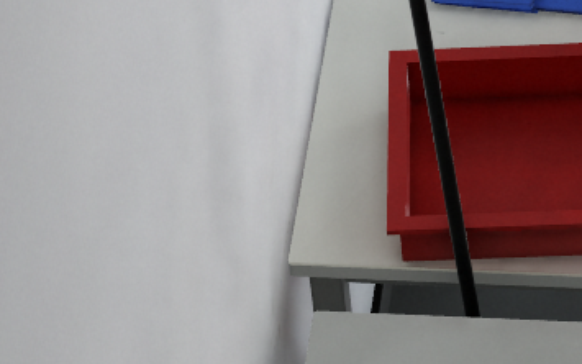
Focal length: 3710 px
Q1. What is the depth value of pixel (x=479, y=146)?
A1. Roughly 446 cm

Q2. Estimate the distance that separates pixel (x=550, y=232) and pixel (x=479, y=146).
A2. Roughly 20 cm

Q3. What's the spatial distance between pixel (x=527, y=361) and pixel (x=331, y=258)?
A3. Roughly 29 cm

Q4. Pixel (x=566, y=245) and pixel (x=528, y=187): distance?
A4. Roughly 12 cm

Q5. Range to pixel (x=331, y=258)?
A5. Roughly 436 cm

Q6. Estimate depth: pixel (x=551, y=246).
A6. Roughly 432 cm

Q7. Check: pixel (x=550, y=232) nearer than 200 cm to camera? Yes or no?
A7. No

